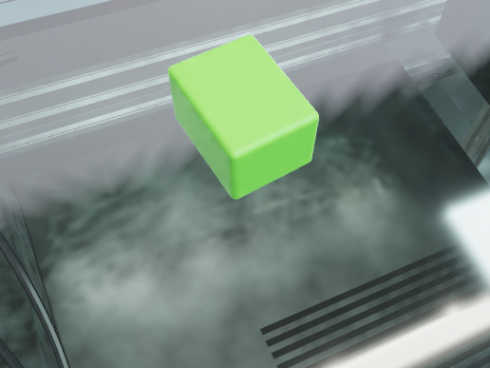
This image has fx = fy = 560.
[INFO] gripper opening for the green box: 5.3 cm
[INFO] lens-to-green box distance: 23.3 cm
